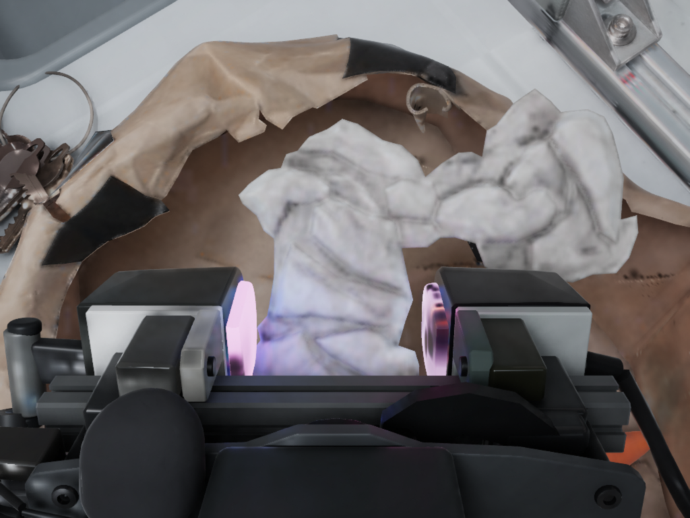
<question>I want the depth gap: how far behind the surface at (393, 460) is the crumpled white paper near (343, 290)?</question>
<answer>About 0.066 m</answer>
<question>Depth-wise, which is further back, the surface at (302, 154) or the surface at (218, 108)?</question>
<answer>The surface at (218, 108)</answer>
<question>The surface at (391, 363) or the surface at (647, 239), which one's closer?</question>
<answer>The surface at (391, 363)</answer>
